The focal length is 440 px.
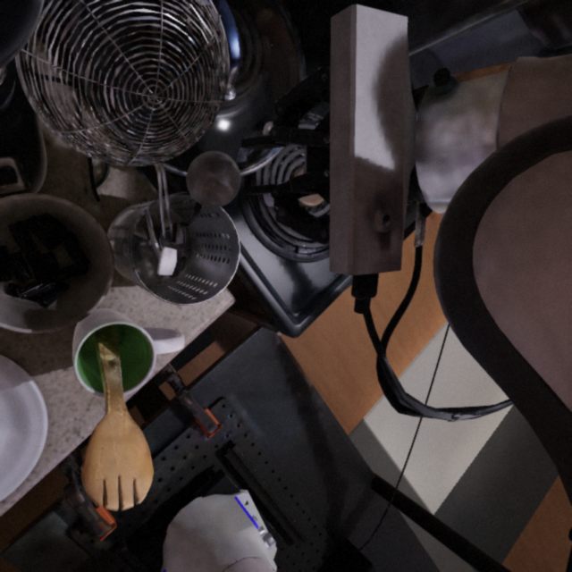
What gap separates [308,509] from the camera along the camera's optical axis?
0.884 meters

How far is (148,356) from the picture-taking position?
1.661 feet

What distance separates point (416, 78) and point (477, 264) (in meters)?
0.654

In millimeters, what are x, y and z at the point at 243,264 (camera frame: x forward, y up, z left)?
(628, 31, 61)

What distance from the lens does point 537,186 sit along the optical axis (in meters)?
0.134

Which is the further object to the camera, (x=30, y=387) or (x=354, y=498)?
(x=354, y=498)

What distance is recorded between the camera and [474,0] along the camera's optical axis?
0.524m

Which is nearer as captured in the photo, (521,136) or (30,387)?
(521,136)

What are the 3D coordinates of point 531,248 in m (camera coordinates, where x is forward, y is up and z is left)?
(0.132, 0.011, -0.074)

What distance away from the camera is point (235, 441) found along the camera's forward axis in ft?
2.572

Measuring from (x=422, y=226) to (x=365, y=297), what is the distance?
88mm

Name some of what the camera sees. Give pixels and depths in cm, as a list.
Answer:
- ladle (213, 180): 43.2 cm
- wire mesh strainer (191, 140): 36.8 cm
- white bowl (89, 293): 54.5 cm
- wooden spatula (100, 462): 39.2 cm

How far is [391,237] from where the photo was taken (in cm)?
24.2

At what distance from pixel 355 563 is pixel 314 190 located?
0.850 meters

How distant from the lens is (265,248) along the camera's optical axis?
0.658 m

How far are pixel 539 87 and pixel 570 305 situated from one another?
150 mm

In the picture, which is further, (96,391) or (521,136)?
(96,391)

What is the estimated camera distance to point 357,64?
0.216 meters
